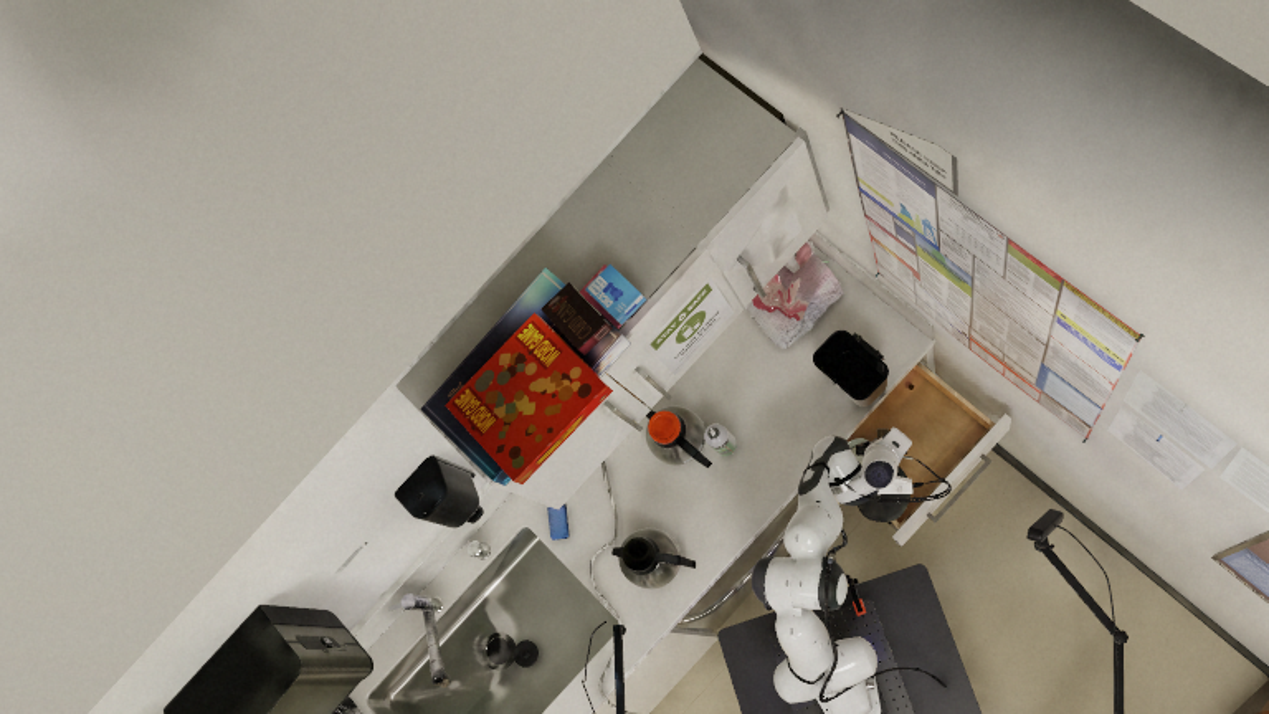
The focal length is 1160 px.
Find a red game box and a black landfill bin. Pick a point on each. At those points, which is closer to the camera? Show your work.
Red game box: pixel (541, 366), depth ≈ 237.9 cm
Black landfill bin: pixel (853, 361), depth ≈ 328.1 cm
Comparison: 237.9 < 328.1
Answer: red game box
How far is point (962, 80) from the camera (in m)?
1.647
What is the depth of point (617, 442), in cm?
288.7
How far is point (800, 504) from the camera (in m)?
2.748
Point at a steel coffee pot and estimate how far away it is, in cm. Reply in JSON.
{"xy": [683, 455], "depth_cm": 325.1}
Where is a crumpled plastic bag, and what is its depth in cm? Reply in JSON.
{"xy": [805, 288], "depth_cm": 328.7}
